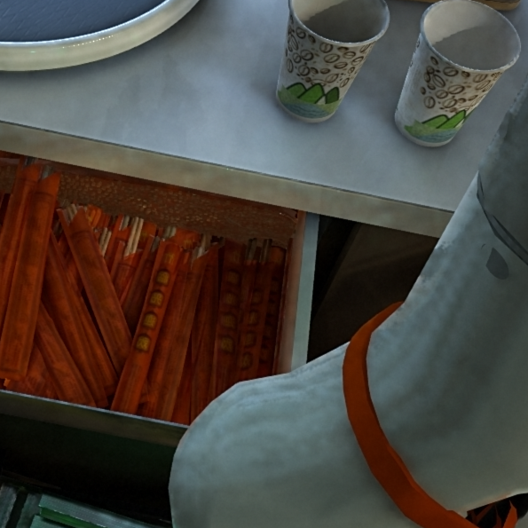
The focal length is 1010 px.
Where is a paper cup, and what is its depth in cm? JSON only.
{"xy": [341, 33], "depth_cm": 94.2}
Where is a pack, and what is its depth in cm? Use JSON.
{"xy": [186, 312], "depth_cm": 98.7}
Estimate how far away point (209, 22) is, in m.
1.014
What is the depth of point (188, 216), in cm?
103.2
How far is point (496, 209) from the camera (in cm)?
34.8
